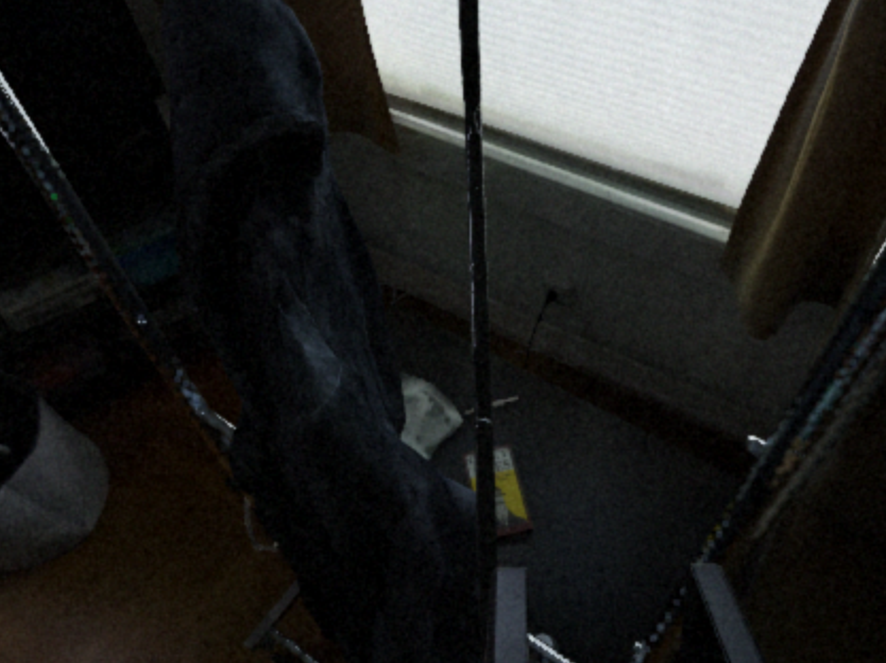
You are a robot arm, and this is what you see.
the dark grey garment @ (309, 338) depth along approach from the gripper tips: 5.4 inches
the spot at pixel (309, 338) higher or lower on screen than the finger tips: higher
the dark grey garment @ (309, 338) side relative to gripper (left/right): left
